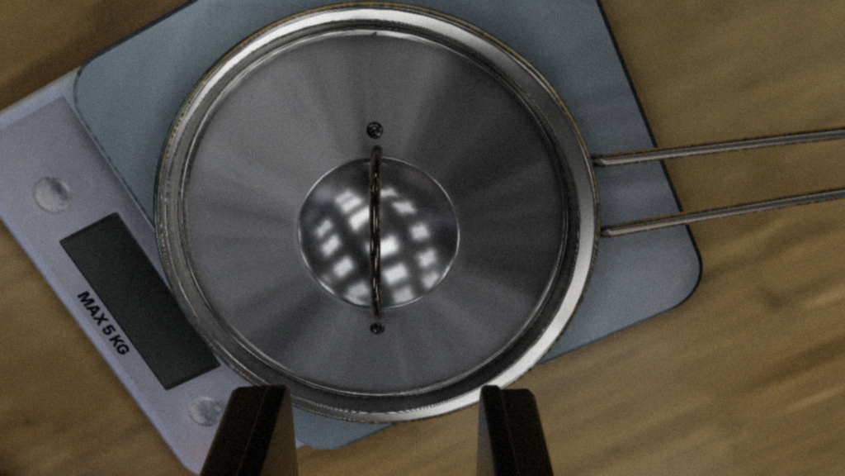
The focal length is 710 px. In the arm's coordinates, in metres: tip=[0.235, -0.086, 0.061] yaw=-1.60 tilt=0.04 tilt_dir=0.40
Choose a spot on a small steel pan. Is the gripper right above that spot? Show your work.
Small steel pan: at (619, 161)
Where the gripper would land: (411, 207)
Gap right in the image ≈ 0.055 m
Gap up in the image ≈ 0.014 m
Image right, in the arm's axes = (cos(yaw), sin(yaw)) = (cos(-1.60), sin(-1.60)) = (-0.029, -1.000)
Image up, in the arm's axes = (-sin(yaw), cos(yaw)) = (1.000, -0.029)
Move = gap right · image right + gap up · image up = 0.055 · (-0.029, -1.000) + 0.014 · (1.000, -0.029) = (0.012, -0.055) m
New position = tip + move = (0.235, -0.086) + (0.012, -0.055) = (0.247, -0.141) m
Distance to move = √(0.012² + (-0.055)²) = 0.056 m
Lined up (within 0.02 m)? 0.056 ≥ 0.02, so no
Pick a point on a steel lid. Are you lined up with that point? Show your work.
Steel lid: at (366, 211)
Where the gripper would land: (411, 207)
Gap right in the image ≈ -0.013 m
Gap up in the image ≈ -0.002 m
Image right, in the arm's axes = (cos(yaw), sin(yaw)) = (cos(-1.60), sin(-1.60)) = (-0.029, -1.000)
Image up, in the arm's axes = (-sin(yaw), cos(yaw)) = (1.000, -0.029)
Move = gap right · image right + gap up · image up = -0.013 · (-0.029, -1.000) + (-0.002) · (1.000, -0.029) = (-0.002, 0.013) m
New position = tip + move = (0.235, -0.086) + (-0.002, 0.013) = (0.233, -0.073) m
Distance to move = √((-0.002)² + 0.013²) = 0.013 m
Lined up (within 0.02 m)? 0.013 < 0.02, so yes
